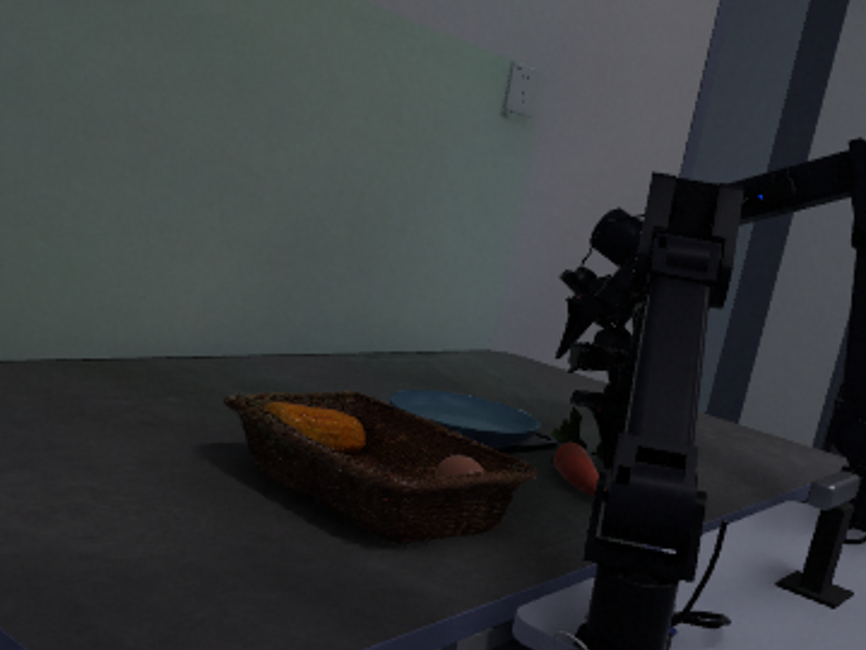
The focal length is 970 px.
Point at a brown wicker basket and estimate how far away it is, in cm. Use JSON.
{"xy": [381, 489], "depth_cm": 84.2}
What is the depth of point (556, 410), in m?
1.575
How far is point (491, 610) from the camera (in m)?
0.797
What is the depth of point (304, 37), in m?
1.424
